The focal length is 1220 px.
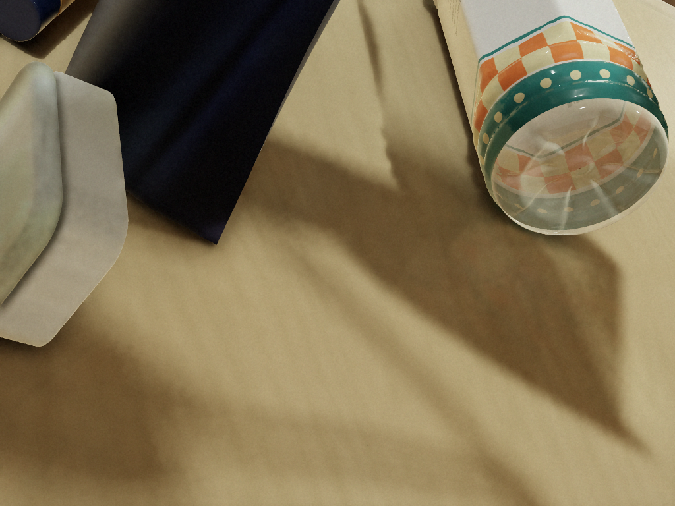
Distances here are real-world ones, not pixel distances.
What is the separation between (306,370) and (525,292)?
0.123 metres

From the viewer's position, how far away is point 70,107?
0.268 m

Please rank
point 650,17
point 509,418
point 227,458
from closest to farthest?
point 227,458 < point 509,418 < point 650,17

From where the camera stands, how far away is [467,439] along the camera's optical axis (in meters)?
0.353

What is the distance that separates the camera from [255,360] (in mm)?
321

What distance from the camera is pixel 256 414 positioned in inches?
12.12

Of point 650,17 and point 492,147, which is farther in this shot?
point 650,17

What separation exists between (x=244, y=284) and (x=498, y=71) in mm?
152

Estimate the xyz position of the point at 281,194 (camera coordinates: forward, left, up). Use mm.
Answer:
(377, 17, 18)

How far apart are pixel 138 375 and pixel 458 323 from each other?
0.425 feet

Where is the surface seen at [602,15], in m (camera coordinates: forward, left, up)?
(0.459, -0.100, 0.089)

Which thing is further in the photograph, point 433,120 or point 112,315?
point 433,120

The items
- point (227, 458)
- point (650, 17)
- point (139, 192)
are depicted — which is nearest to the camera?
point (227, 458)

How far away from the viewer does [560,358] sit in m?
0.413

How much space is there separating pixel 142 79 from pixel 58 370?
77 millimetres

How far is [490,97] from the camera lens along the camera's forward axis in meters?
0.438

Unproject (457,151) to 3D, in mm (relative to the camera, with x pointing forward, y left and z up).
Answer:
(465, -46, 38)

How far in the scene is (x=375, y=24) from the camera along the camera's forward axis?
49.3 centimetres

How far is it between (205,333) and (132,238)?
0.106 ft

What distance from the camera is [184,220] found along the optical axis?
33.5cm

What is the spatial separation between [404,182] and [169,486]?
0.587 feet

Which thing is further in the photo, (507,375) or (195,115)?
(507,375)

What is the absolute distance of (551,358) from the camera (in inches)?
16.11
